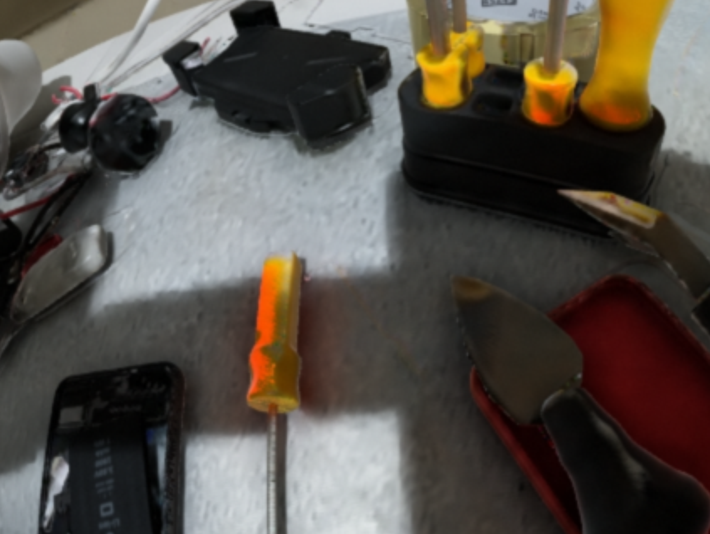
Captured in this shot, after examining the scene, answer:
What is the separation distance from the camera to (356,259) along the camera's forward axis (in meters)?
0.19

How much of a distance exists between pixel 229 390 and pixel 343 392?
0.139 ft

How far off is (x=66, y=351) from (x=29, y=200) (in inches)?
5.72

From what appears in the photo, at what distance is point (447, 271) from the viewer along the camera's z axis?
176 millimetres

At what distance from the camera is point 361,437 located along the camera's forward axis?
0.15 m

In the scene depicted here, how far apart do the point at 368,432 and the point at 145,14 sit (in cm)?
32.9

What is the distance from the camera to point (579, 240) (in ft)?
0.56

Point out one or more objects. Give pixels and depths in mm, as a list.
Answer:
- black phone battery (106,486): 147 mm
- yellow screwdriver (284,371): 152 mm

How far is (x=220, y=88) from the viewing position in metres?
0.26

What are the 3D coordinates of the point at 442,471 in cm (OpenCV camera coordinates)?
(2.4, 6.0, 13.6)

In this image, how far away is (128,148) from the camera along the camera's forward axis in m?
0.25

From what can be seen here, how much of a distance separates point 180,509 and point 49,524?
0.194 ft

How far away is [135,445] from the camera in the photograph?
0.15 metres

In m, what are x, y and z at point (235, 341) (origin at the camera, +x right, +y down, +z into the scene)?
(-0.044, 0.026, 0.180)

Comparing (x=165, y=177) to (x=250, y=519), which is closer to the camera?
(x=250, y=519)

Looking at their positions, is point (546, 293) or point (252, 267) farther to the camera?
point (252, 267)

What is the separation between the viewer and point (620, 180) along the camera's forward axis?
0.481ft

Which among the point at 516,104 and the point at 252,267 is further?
the point at 252,267
